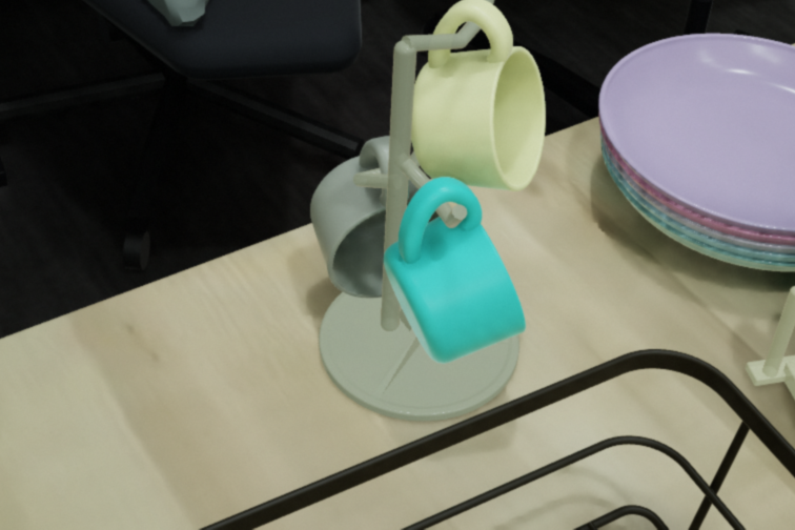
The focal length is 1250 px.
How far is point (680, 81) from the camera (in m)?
0.728
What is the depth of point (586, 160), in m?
0.714
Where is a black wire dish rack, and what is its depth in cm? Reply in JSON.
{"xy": [288, 505], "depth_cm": 40.9}
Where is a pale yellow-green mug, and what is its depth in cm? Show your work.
Pixel: (484, 133)
Edges: (473, 185), (488, 2)
Size in pixels = sqrt((488 - 473)^2 + (185 - 2)^2) = 184 px
True size ≈ 7.8 cm
Depth = focal length * true size / size in pixels = 1250 * 7.8 / 184 = 53.0 cm
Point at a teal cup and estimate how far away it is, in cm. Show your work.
Pixel: (474, 309)
Edges: (415, 194), (479, 349)
Size in pixels = sqrt((479 - 415)^2 + (349 - 194)^2) = 168 px
True size ≈ 7.4 cm
Depth = focal length * true size / size in pixels = 1250 * 7.4 / 168 = 55.1 cm
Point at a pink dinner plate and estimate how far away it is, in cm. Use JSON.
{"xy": [738, 231], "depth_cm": 61.2}
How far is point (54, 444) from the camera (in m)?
0.531
